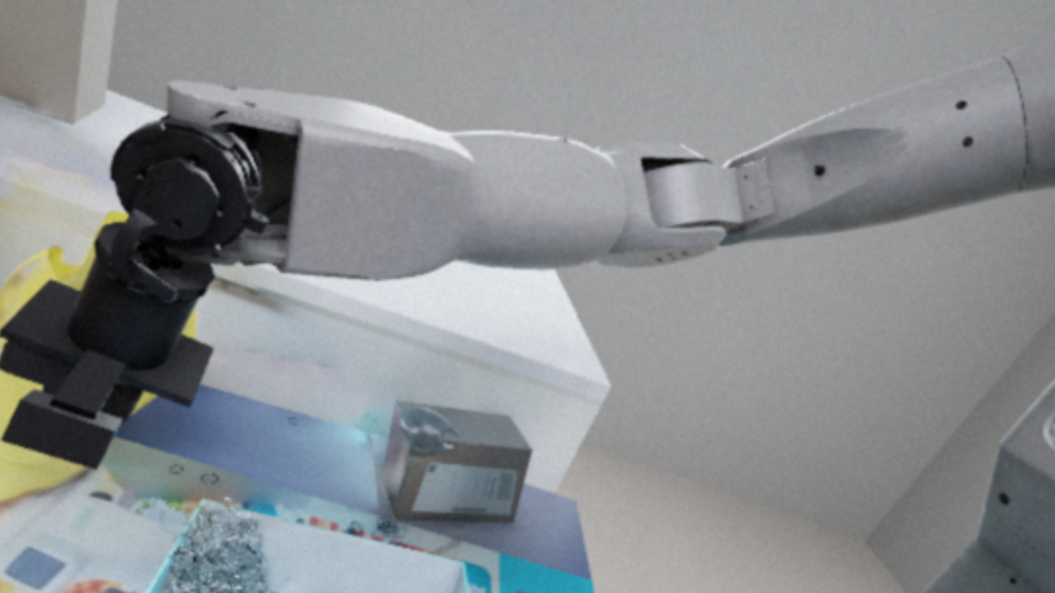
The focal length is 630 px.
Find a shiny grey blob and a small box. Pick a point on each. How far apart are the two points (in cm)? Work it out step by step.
Shiny grey blob: at (428, 432), depth ≈ 78.4 cm
Small box: at (470, 476), depth ≈ 82.9 cm
Difference across the image ≈ 8.1 cm
Depth difference = 82.9 − 78.4 = 4.5 cm
Straight-line distance = √(difference across the image² + depth difference²) = √(8.1² + 4.5²) = 9.3 cm
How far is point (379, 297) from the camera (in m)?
0.885
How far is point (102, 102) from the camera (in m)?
1.129
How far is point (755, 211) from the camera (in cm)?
60.2
